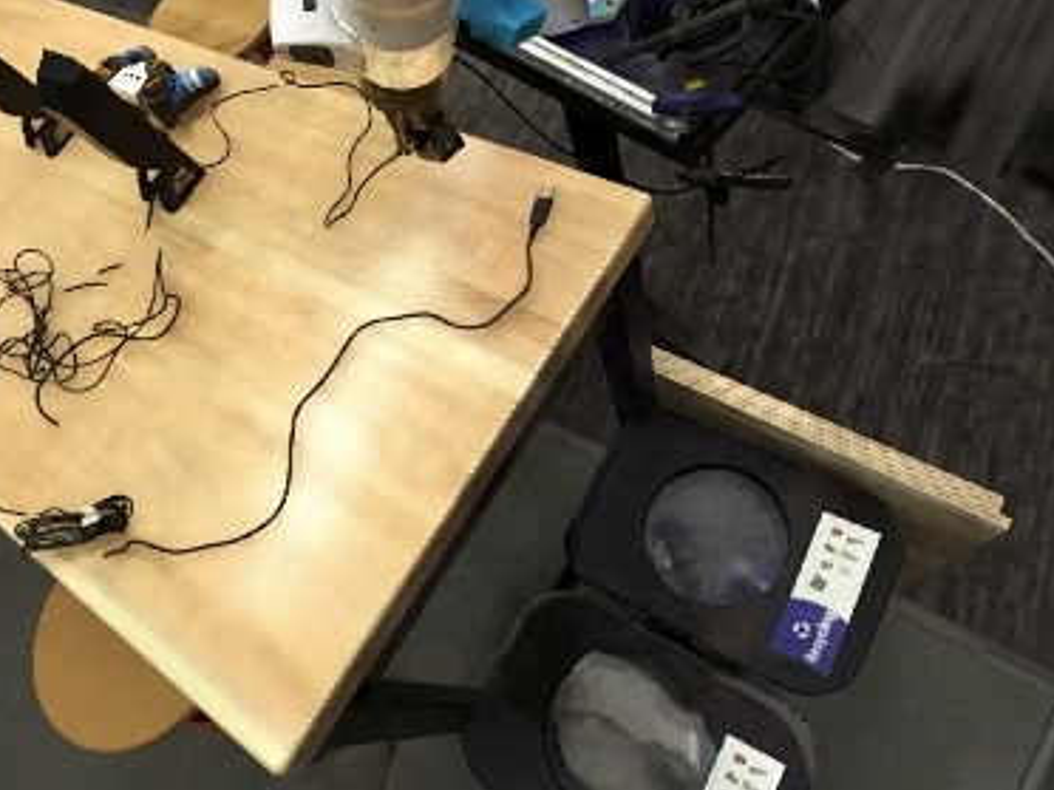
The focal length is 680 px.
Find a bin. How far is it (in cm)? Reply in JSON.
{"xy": [593, 726], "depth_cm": 89.8}
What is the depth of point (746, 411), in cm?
91.8
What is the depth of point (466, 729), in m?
0.957
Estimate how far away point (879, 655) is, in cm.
131.0
